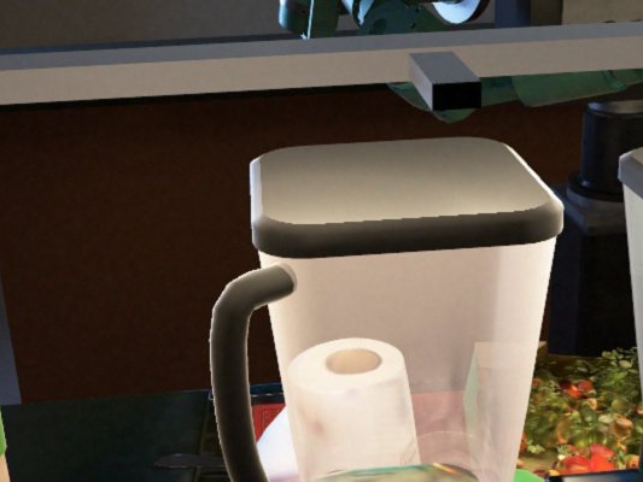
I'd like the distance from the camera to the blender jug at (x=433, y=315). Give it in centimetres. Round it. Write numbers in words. fifty-four centimetres
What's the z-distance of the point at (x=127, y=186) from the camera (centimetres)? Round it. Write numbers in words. two hundred thirty-two centimetres
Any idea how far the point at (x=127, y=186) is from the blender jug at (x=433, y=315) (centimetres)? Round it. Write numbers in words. one hundred eighty-five centimetres
